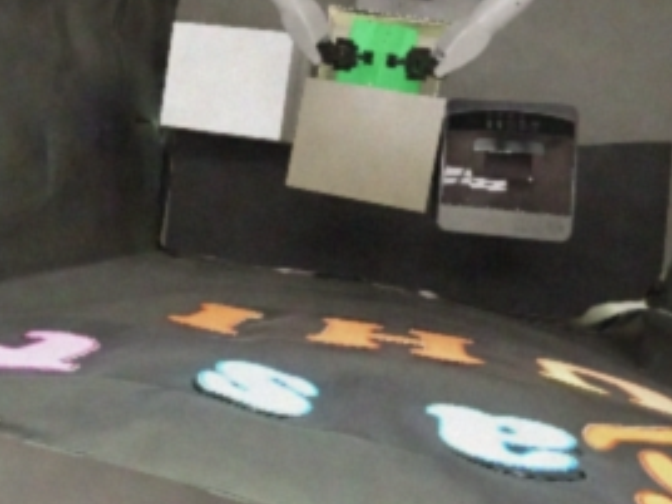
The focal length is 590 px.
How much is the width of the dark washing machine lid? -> 0.25 m
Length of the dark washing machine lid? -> 0.41 m
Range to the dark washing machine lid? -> 2.02 m
